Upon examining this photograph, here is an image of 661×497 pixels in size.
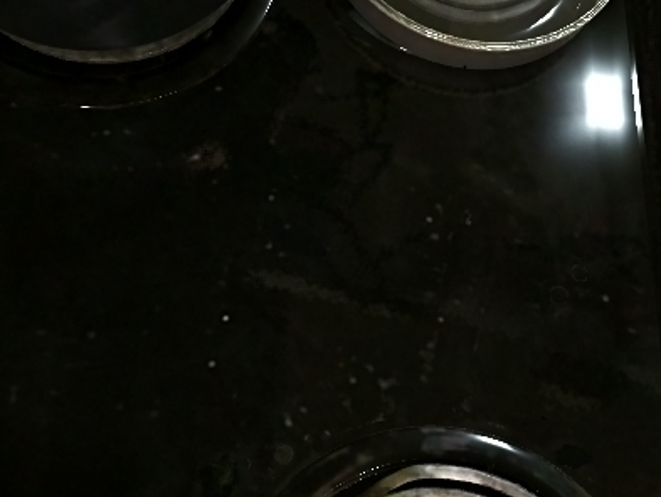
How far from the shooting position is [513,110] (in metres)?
0.530

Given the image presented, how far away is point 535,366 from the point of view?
478mm

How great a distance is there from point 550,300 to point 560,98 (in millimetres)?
137

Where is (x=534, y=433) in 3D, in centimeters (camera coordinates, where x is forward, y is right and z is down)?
(46.6, 11.6, 10.6)

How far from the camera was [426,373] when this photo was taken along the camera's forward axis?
18.52 inches

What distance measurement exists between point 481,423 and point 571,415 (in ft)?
0.176

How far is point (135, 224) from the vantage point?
1.575 feet

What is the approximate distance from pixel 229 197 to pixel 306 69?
3.90 inches

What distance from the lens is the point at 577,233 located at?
508 millimetres

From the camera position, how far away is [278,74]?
1.706 ft

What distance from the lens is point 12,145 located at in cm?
48.7

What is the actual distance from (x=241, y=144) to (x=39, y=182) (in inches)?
4.66

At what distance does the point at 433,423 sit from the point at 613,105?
0.243 metres

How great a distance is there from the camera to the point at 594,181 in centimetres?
52.0

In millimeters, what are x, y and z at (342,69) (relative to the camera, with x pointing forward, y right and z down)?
(526, 8, -113)

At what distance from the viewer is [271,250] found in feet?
1.588

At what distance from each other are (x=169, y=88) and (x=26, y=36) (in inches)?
3.35

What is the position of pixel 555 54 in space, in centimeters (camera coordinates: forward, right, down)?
(54.7, 14.9, -12.8)
